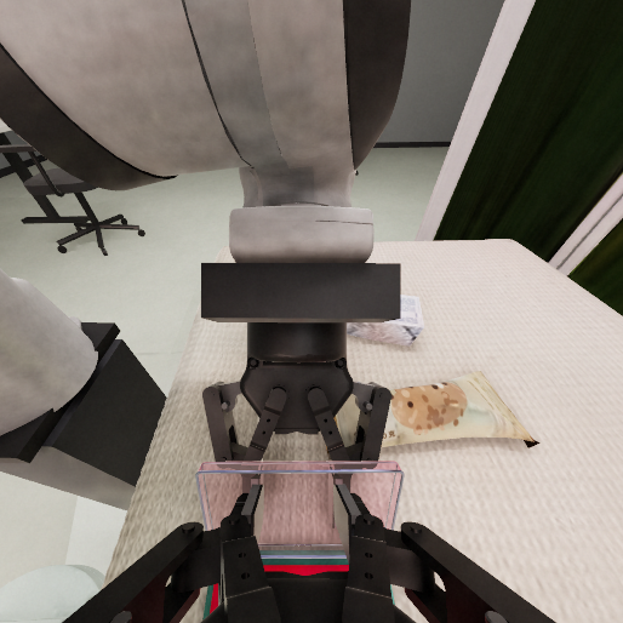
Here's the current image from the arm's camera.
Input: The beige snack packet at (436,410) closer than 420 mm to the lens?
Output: Yes.
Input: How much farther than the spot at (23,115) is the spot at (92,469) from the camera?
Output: About 149 mm.
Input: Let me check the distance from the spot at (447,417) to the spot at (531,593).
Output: About 118 mm.
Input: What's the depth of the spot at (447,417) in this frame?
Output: About 222 mm.
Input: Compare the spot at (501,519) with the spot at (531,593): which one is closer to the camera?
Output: The spot at (531,593).
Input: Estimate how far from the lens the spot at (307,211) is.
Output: About 107 mm.
